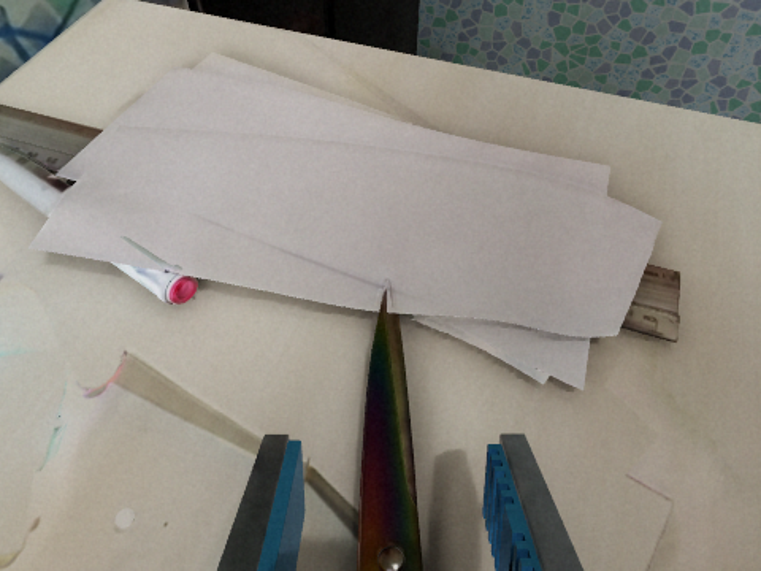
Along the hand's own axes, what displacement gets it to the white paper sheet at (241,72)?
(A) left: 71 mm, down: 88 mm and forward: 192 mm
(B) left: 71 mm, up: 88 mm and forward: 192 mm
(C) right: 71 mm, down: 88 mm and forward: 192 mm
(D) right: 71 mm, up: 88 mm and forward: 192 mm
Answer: (B)
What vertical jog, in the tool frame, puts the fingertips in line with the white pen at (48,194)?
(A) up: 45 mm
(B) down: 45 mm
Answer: (A)
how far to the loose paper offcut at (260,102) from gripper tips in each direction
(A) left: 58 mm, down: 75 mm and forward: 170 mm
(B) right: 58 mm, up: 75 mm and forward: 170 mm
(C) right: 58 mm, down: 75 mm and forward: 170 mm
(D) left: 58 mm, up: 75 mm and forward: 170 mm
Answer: (D)
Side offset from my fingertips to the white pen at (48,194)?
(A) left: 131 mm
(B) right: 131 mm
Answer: (A)
